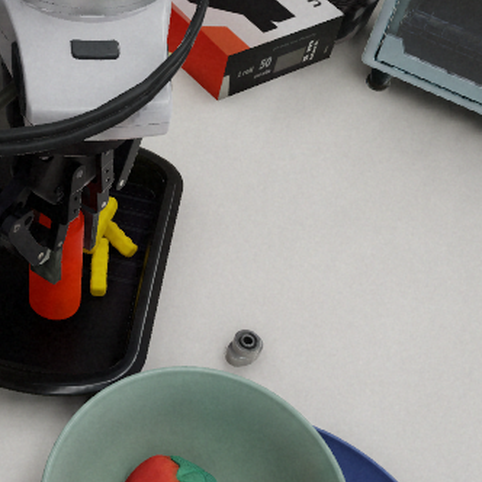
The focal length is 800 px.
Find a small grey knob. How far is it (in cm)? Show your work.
Pixel: (247, 344)
Endpoints: (229, 363), (257, 335)
Apparent span = √((257 - 229)² + (363 - 335)²) = 40 px
Physical span ≈ 2.9 cm
Distance = focal length × physical span / apparent span = 800 × 2.9 / 40 = 58.0 cm
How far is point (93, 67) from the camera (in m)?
0.334
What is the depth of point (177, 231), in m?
0.666
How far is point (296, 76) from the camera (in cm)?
83.3
